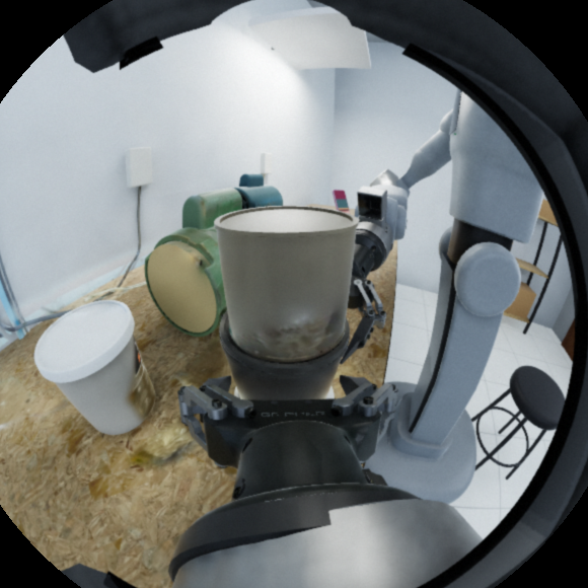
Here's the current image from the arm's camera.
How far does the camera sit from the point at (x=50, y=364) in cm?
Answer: 13.4 centimetres
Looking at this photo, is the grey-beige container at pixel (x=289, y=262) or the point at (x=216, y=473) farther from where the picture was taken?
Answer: The point at (x=216, y=473)
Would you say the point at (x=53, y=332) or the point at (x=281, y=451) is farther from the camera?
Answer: The point at (x=53, y=332)
